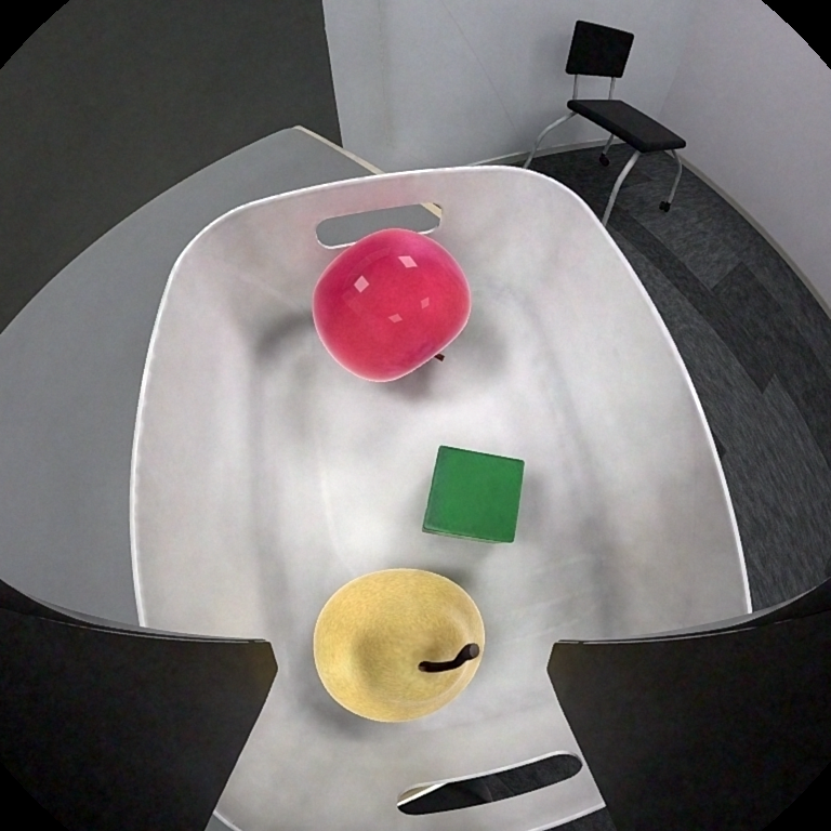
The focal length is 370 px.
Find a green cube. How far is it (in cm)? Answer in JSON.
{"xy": [463, 478], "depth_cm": 15.8}
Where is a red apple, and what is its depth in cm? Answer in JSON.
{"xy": [411, 303], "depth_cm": 15.2}
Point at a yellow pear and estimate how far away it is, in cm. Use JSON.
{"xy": [405, 655], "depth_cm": 9.4}
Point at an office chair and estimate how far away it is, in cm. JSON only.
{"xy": [587, 48], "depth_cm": 85.6}
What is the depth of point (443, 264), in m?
0.16
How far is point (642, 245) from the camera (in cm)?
137.0
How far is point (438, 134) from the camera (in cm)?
124.2
